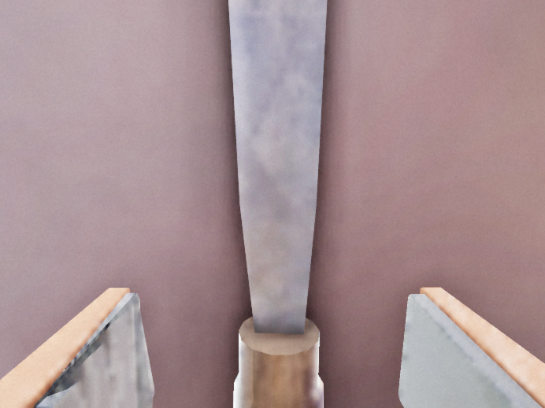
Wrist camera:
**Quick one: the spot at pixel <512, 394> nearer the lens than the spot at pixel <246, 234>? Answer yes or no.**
Yes

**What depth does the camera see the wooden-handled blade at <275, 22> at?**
7.4 cm

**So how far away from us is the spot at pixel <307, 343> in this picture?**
8.3 cm

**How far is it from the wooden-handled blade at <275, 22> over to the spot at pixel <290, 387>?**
8.7 cm

